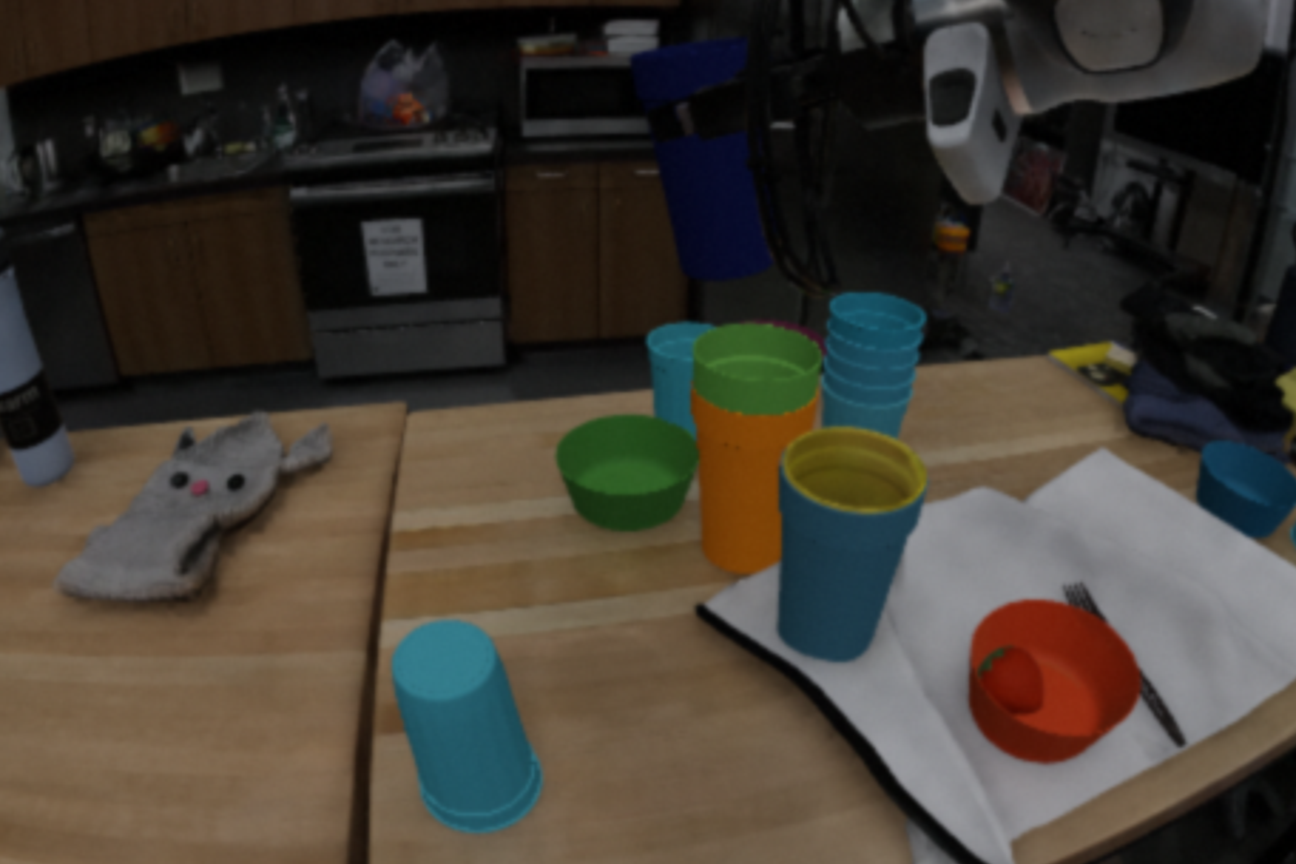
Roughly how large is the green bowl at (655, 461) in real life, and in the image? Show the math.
Physical size ~ 11.4 cm
Edges: (560, 473), (692, 473)
Size in pixels = 692 - 560 = 132 px
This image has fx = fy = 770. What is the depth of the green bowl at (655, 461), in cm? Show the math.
Distance = focal length * physical size / size in pixels = 770 * 11.4 / 132 = 66.5 cm
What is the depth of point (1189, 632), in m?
0.507
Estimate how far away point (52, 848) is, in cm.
30.1
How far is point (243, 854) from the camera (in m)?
0.338
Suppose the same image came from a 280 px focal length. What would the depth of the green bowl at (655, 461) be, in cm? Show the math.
Distance = focal length * physical size / size in pixels = 280 * 11.4 / 132 = 24.2 cm
